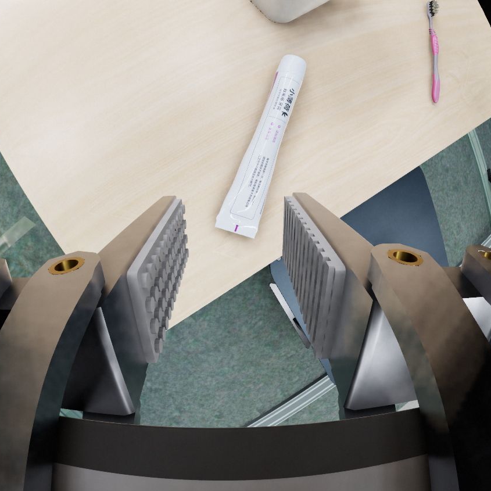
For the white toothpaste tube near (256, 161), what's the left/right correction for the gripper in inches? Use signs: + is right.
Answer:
0.9
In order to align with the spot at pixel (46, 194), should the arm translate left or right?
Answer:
left
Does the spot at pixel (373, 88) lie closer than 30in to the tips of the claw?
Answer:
yes
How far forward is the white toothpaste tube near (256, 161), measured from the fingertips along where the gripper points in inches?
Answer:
8.0
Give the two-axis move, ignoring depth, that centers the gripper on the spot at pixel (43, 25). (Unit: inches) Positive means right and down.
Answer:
[-7.9, -6.7]
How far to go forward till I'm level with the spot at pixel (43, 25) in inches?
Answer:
8.4
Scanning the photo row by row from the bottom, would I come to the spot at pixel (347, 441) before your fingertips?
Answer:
yes
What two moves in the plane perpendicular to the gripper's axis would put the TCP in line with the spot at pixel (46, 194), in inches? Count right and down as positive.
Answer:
[-7.4, 0.8]
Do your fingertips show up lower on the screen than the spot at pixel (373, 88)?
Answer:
yes
